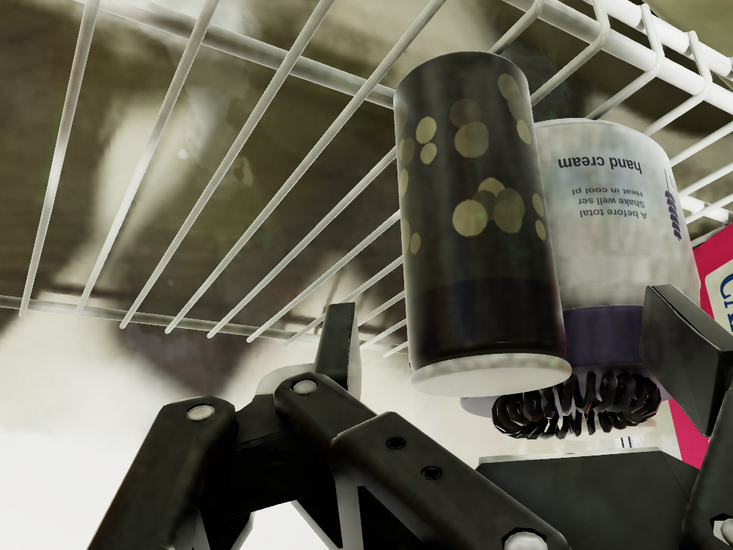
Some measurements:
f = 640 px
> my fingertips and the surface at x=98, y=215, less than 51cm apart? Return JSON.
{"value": true}
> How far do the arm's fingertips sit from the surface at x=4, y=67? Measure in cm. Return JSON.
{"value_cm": 40.9}
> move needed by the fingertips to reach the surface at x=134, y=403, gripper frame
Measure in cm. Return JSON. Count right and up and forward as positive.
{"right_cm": -18.3, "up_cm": -14.6, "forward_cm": 17.9}
